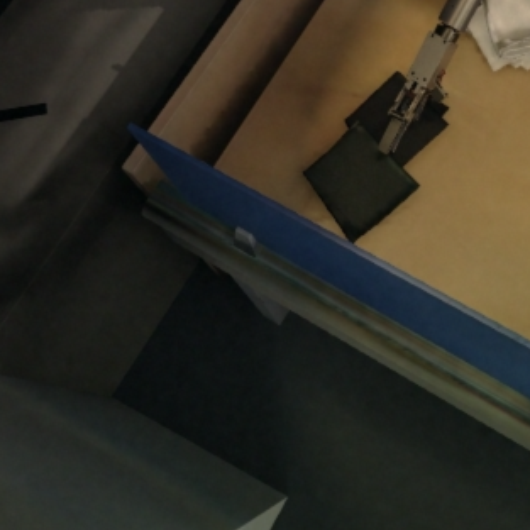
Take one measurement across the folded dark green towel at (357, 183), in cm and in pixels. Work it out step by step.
Real span ≈ 17.3 cm
Edge pixels: (327, 150), (387, 216)
Apparent span = √((387 - 327)² + (216 - 150)²) = 89 px
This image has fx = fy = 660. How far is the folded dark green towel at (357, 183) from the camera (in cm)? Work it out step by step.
Depth = focal length · real span / apparent span = 660 · 17.3 / 89 = 128.3 cm
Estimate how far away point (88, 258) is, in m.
1.445
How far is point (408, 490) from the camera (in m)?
1.849
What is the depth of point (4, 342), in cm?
132.2
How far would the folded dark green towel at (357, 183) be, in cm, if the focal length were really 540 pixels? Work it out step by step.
Depth = focal length · real span / apparent span = 540 · 17.3 / 89 = 105.0 cm
